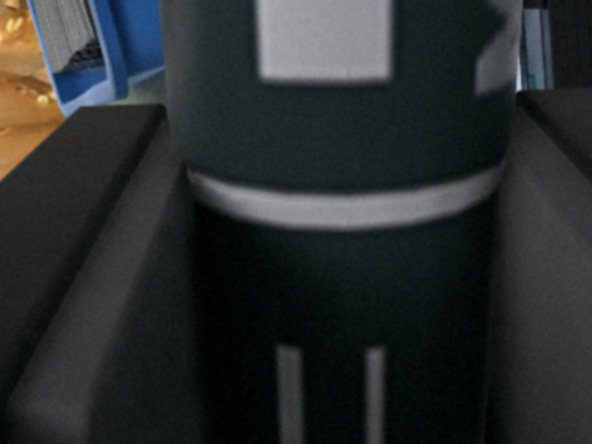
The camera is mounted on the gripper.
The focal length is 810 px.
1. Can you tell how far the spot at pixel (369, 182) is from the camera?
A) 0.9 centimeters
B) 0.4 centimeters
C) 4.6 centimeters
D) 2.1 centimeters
C)
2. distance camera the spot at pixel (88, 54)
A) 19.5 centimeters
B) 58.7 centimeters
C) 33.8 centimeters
B)
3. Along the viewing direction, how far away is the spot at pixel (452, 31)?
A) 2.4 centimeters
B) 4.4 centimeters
B)
